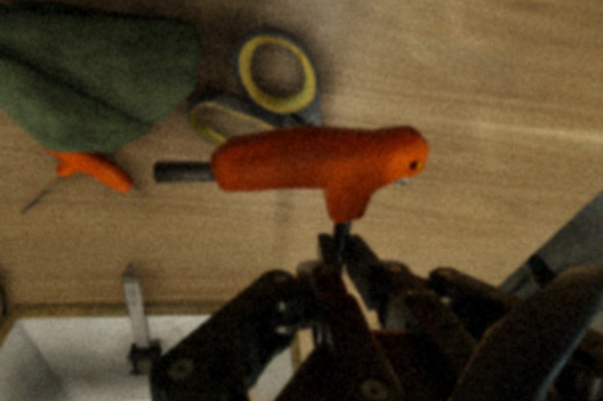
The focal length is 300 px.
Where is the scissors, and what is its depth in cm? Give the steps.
Position in the image: (304, 108)
Opposite edges: (241, 36), (259, 123)
Size in the image = √((259 − 241)² + (123 − 36)²) = 89 px
Physical size ≈ 5.5 cm
Depth = focal length × physical size / size in the image = 300 × 5.5 / 89 = 18.5 cm
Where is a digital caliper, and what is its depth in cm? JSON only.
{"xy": [140, 358], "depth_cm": 37.6}
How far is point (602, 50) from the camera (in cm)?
22.5
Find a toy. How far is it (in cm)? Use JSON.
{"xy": [90, 72], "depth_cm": 15.2}
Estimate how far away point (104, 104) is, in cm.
16.5
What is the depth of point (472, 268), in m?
0.406
